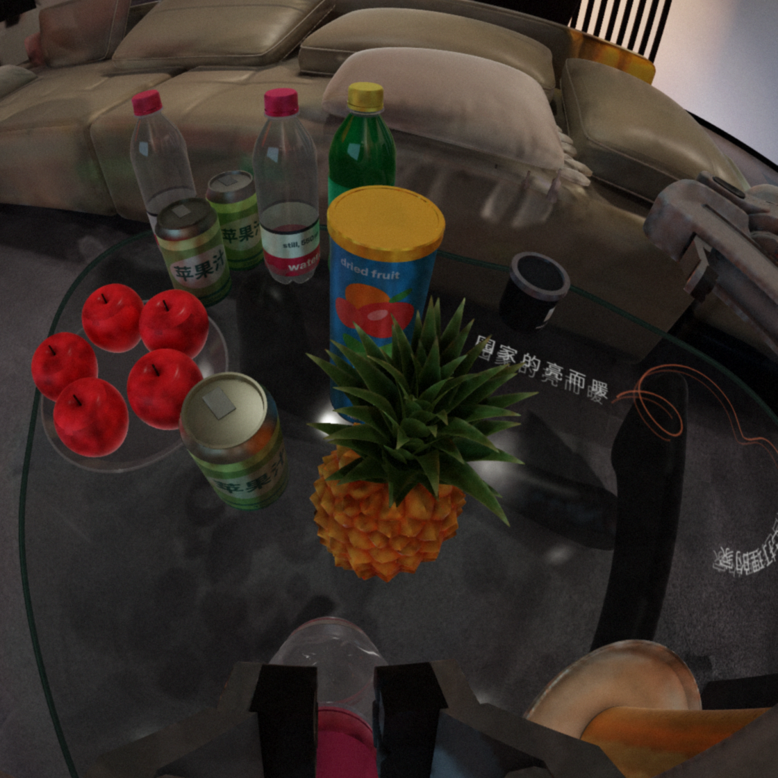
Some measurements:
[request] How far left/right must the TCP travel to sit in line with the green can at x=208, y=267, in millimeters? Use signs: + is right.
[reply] -131
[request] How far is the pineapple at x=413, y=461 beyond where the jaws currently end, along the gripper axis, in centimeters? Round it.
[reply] 13
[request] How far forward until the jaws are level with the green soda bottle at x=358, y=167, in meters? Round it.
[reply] 0.25
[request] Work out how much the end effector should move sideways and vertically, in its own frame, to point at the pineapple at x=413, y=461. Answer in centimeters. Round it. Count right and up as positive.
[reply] +4, +3
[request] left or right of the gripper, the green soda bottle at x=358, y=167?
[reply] right
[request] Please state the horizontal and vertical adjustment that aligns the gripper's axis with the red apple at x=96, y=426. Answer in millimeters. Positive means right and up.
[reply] -195, +44
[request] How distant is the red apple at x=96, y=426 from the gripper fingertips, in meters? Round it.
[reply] 0.32
